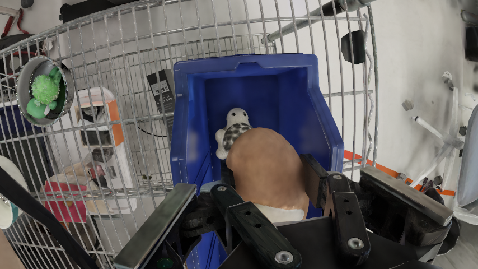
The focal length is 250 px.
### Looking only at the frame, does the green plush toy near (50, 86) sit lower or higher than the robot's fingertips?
higher

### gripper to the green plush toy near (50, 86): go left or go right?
left

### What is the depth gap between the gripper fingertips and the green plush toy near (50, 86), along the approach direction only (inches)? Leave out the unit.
4.9

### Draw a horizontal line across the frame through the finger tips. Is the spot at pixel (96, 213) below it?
yes

